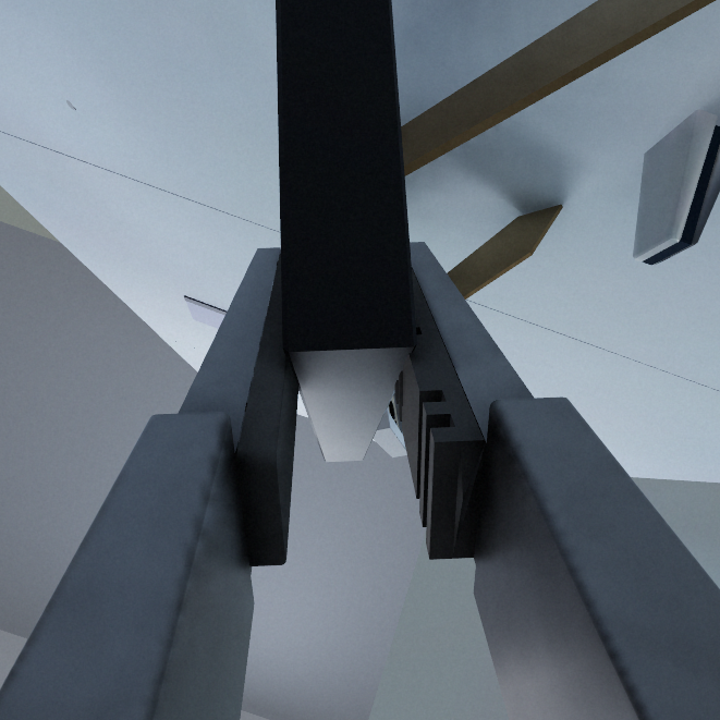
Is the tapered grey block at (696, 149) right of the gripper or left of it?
right
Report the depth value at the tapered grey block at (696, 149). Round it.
27 centimetres
